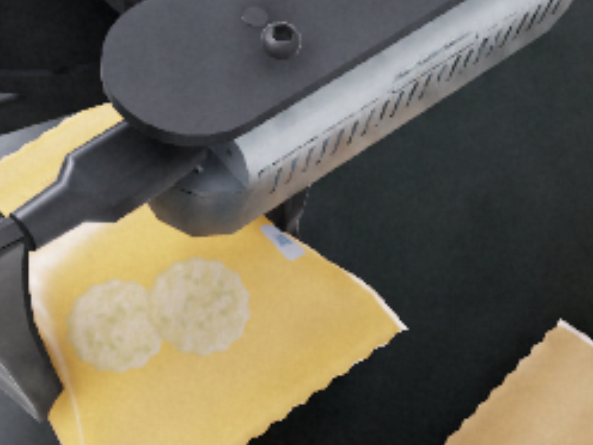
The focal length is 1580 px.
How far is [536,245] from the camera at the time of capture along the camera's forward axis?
43.0 cm

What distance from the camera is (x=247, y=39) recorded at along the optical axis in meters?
0.227

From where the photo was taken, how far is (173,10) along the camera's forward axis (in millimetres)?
228

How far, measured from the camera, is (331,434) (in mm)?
393

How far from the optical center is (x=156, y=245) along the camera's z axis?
35.3 centimetres

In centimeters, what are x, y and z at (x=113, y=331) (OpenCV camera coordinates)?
(-3.9, 2.3, 34.2)

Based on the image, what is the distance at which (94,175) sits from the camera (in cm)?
21.9

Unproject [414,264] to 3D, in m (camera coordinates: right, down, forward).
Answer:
(0.032, 0.011, 0.426)

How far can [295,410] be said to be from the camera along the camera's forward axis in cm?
39.7

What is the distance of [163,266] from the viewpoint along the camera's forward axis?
1.148ft

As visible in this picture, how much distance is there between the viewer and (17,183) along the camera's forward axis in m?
0.382
